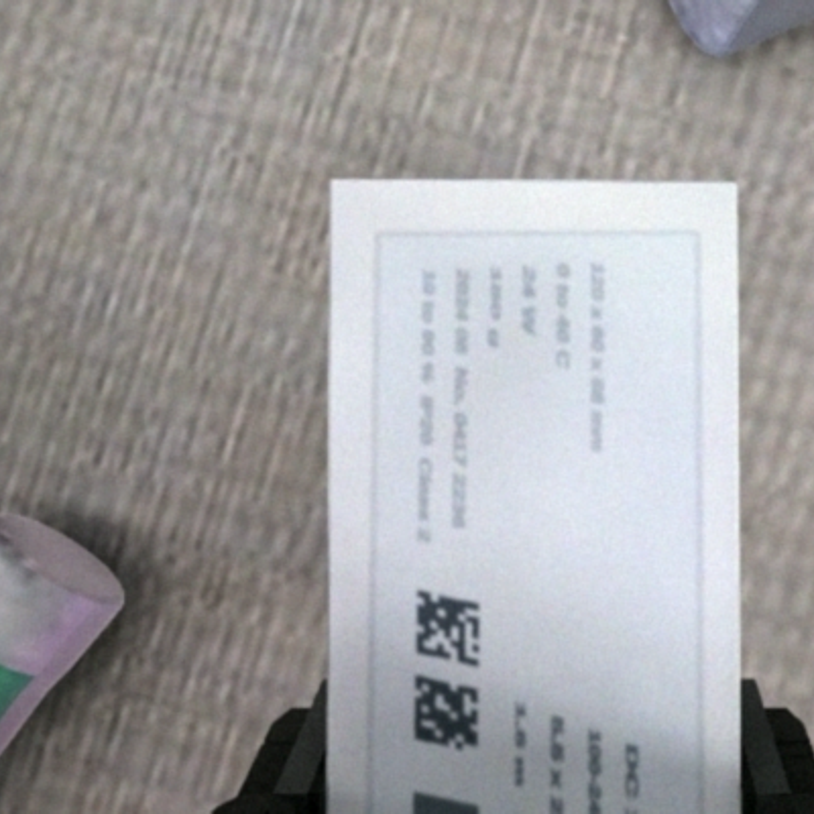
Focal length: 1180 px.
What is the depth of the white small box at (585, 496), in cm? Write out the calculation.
True size ≈ 6.1 cm
Opposite edges: (327, 496), (738, 496)
Size in the image = 738 − 327 = 411 px
Depth = focal length × true size ÷ size in the image = 1180 × 6.1 ÷ 411 = 17.5 cm
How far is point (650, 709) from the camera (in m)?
0.173
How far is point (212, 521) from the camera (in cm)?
34.6
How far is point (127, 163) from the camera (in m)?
0.353
